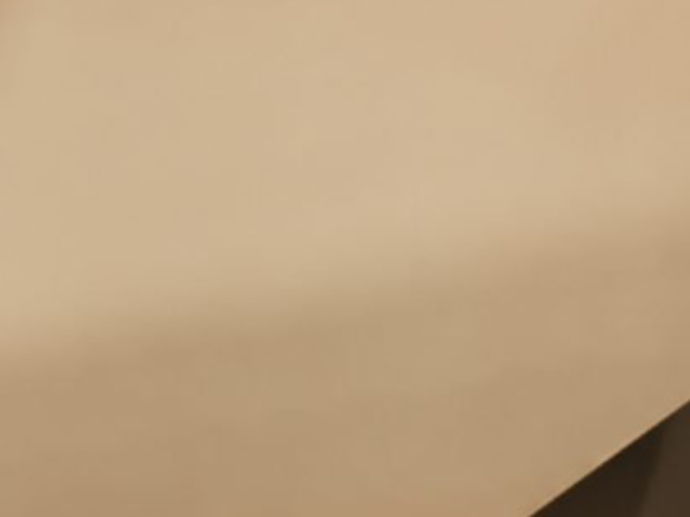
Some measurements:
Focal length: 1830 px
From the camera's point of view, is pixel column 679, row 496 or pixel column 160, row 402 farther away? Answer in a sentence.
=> When pixel column 160, row 402 and pixel column 679, row 496 are compared by camera distance, the farther is pixel column 679, row 496.
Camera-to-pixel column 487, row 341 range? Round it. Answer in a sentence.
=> Along the camera's viewing axis, pixel column 487, row 341 is 0.06 m out.
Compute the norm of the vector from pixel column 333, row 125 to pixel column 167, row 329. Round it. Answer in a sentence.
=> The 3D distance between pixel column 333, row 125 and pixel column 167, row 329 comes to 0.01 m.
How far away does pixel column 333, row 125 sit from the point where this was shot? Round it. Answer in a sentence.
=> From the viewpoint of this photo, pixel column 333, row 125 is 0.05 m away.
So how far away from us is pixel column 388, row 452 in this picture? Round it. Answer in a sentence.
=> Along the camera's viewing axis, pixel column 388, row 452 is 0.06 m out.
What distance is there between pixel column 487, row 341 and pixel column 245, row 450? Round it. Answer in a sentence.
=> From pixel column 487, row 341 to pixel column 245, row 450 it is 0.01 m.
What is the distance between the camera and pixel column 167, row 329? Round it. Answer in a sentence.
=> In camera coordinates, pixel column 167, row 329 has a depth of 0.06 m.
